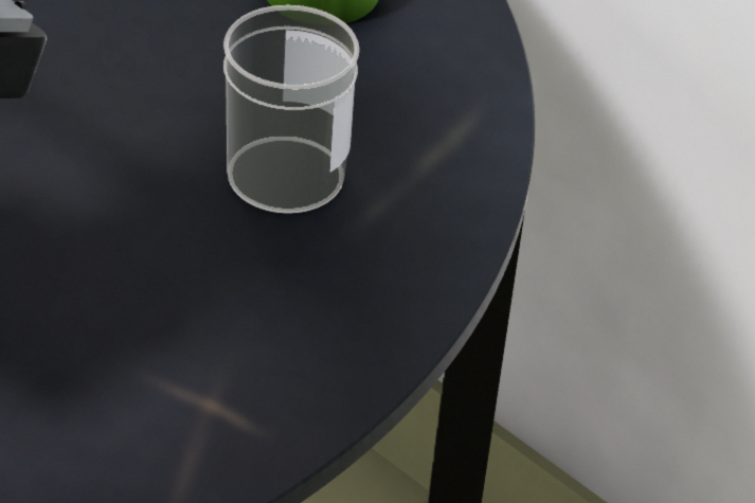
### Need to know how long the clear round container is before moving on. Answer in centimeters. Answer in JSON.
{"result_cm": 7.8}

### Please work out how wide the clear round container is. Answer in centimeters. Answer in JSON.
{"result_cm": 4.6}

### The clear round container — depth (centimeters)? Answer in JSON.
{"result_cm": 84.7}

